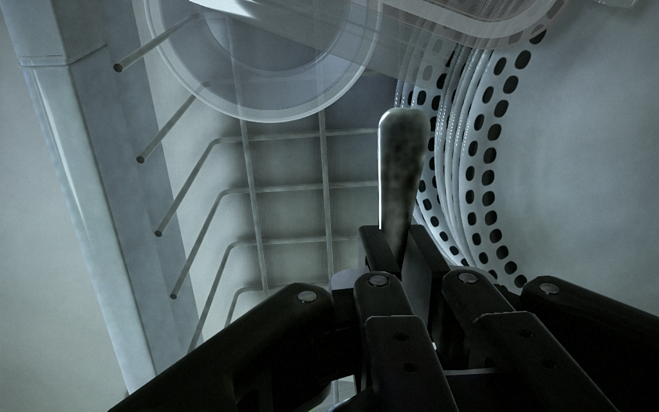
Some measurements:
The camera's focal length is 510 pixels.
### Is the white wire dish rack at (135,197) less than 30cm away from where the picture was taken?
yes

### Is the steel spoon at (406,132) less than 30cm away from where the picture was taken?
yes

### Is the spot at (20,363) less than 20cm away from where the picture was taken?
no

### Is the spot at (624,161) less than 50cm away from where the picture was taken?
yes

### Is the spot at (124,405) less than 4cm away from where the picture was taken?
no

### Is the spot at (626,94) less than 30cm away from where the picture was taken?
yes

